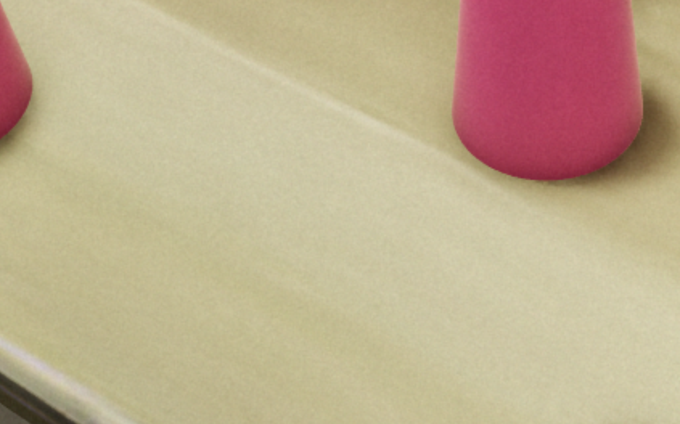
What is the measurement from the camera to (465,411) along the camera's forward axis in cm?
57.2

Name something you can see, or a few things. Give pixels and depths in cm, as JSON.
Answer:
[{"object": "pink cup", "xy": [532, 16], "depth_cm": 57.6}]

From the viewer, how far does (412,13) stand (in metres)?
0.673

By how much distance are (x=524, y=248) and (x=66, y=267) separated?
0.138 meters

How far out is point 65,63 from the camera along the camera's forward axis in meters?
0.673

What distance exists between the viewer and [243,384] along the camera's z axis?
58.4 centimetres

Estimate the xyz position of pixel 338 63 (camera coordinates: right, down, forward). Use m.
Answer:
(-0.001, -0.048, 0.662)

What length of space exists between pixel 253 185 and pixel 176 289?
45 mm

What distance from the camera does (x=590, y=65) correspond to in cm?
59.2

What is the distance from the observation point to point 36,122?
0.657 meters

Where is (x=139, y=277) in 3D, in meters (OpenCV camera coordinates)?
(-0.060, 0.020, 0.613)

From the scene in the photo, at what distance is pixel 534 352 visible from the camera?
0.582 metres

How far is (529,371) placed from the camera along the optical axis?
1.898ft
